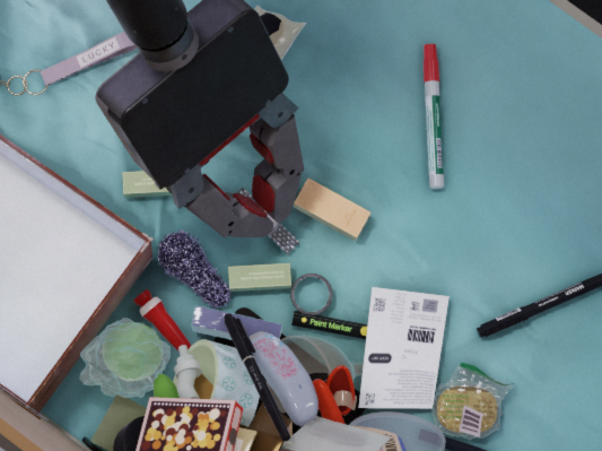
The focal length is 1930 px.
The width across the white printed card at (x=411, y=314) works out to 0.07 m.
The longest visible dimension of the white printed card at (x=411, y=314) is 0.11 m.
